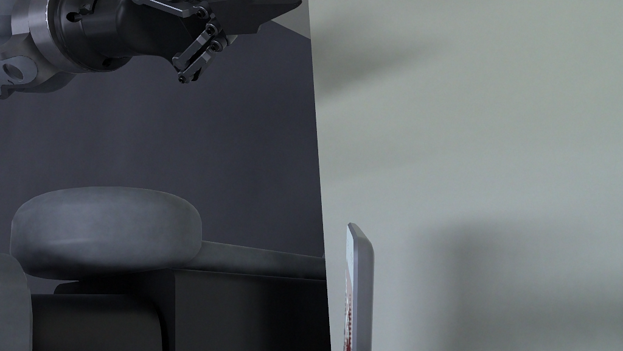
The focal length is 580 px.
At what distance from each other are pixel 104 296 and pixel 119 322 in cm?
2.8

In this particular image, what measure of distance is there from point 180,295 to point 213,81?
1.594 m

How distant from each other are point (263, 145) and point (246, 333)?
1.270 m

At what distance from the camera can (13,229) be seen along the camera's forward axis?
41.7cm

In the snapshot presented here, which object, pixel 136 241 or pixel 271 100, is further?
pixel 271 100

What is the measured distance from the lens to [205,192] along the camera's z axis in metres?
1.877

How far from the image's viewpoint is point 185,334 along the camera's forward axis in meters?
0.415

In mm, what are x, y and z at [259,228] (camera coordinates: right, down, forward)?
(-152, 153, 1676)

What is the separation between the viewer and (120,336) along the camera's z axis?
1.247ft

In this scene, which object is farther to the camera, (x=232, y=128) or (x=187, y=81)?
(x=232, y=128)

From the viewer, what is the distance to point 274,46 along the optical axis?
175.7cm

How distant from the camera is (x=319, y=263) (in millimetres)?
616

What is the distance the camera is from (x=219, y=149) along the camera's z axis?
186.3 centimetres

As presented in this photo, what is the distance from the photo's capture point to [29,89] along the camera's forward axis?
497 mm

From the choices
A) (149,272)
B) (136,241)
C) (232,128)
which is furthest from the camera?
(232,128)

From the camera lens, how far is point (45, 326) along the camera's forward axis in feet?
1.138

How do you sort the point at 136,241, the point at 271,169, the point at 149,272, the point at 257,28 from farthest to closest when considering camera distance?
the point at 271,169 > the point at 149,272 > the point at 136,241 > the point at 257,28

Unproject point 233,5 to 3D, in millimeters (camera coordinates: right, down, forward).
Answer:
(-46, -100, 340)

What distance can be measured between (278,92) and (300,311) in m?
1.223

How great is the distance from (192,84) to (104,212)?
1.687m

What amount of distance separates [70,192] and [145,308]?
3.81 inches

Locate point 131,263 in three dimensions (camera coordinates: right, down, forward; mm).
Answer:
(-128, 62, 409)

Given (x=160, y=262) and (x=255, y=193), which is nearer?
(x=160, y=262)
